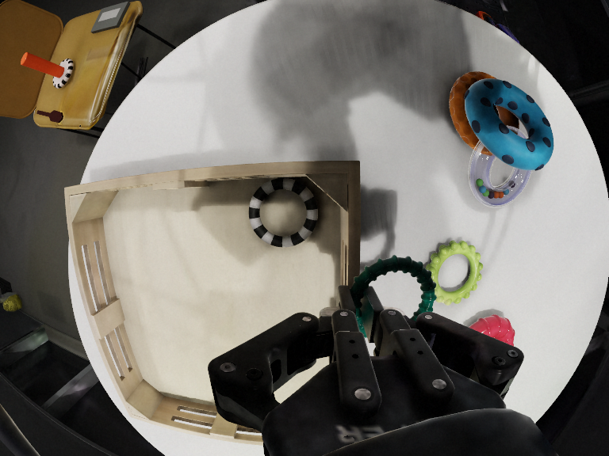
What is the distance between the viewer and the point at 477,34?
195 mm

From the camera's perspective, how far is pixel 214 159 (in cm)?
23.0

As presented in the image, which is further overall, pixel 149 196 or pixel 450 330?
pixel 149 196

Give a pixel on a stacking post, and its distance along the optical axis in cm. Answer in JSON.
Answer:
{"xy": [59, 72], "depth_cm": 46.1}

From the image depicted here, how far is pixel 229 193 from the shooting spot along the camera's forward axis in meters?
0.232

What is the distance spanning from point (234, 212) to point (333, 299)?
12.5 centimetres

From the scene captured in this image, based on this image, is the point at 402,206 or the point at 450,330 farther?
the point at 402,206

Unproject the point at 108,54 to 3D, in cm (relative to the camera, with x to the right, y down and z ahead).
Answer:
(-57.2, -50.7, 49.2)

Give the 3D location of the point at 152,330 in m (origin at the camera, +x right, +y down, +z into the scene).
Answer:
(-0.181, 0.122, 0.260)

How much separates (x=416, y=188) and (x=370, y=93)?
0.098m

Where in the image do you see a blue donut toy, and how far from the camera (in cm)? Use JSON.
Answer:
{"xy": [540, 141], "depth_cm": 14.6}

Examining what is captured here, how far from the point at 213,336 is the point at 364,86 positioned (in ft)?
0.972

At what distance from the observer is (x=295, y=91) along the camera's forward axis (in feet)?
0.713

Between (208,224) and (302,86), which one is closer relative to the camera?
(302,86)

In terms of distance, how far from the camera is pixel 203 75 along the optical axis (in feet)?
0.709

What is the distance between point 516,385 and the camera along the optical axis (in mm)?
268

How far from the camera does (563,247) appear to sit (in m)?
0.231

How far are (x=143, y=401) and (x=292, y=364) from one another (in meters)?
0.293

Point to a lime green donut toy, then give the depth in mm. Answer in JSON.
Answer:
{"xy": [474, 270], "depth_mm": 228}

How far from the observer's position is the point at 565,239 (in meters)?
0.229
